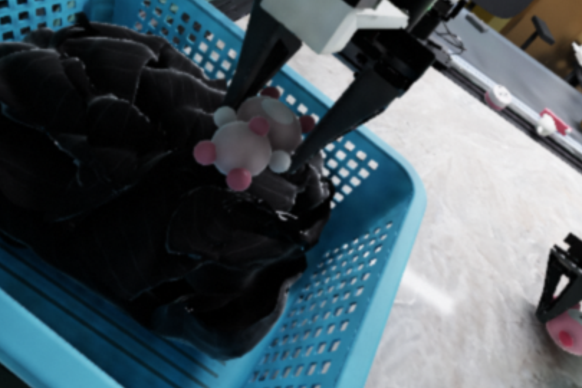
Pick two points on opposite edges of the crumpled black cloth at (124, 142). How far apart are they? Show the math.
True size ~ 17.5 cm
Endpoints: (45, 262), (184, 54)
Size in the image = sqrt((184 - 45)**2 + (262 - 54)**2) = 250 px
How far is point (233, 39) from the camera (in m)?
0.336
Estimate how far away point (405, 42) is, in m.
0.204
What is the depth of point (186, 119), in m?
0.256
